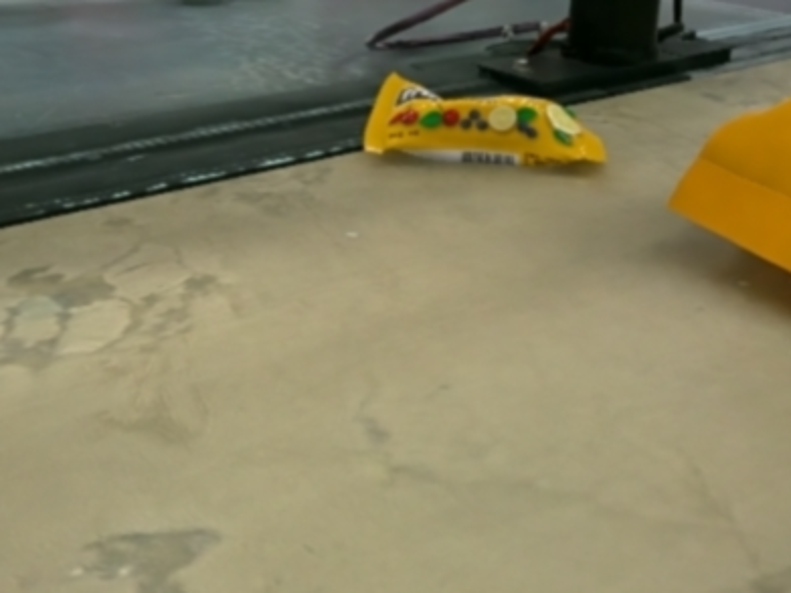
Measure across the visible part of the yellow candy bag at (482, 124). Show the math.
True size: about 12.1 cm
Edges: (372, 111), (598, 138)
Apparent size = sqrt((598 - 372)^2 + (138 - 111)^2) = 228 px
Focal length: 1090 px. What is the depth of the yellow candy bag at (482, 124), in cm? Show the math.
Distance = focal length * true size / apparent size = 1090 * 12.1 / 228 = 57.8 cm
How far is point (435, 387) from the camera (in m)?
0.36
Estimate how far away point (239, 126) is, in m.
0.62
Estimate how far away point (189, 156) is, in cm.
57.9
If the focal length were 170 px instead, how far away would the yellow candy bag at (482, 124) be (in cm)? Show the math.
Distance = focal length * true size / apparent size = 170 * 12.1 / 228 = 9.0 cm
